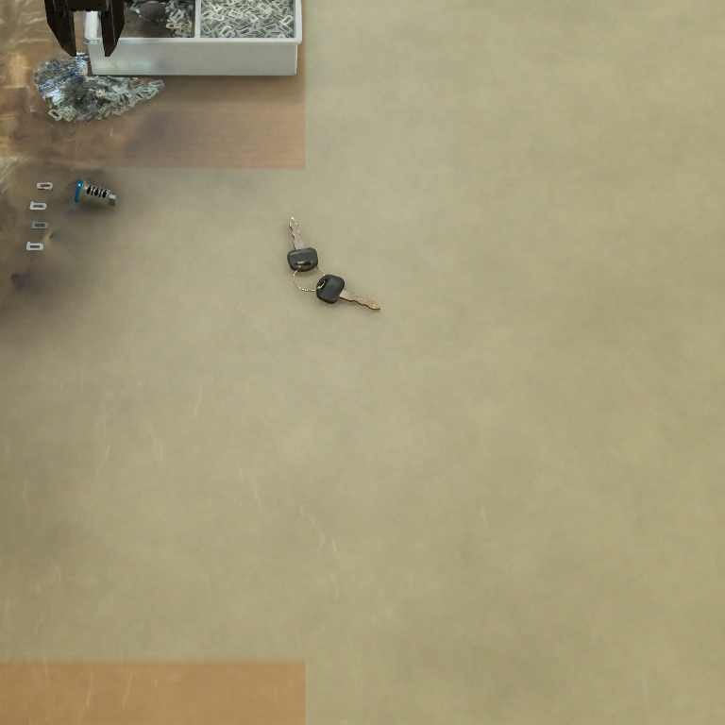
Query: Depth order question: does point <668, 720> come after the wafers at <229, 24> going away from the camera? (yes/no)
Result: No
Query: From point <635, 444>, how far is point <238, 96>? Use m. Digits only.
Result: 0.4
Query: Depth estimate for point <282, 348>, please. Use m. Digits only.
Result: 1.2
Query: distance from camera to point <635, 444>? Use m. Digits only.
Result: 1.2
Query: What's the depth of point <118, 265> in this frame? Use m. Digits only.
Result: 1.2
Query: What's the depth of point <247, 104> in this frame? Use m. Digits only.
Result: 1.3
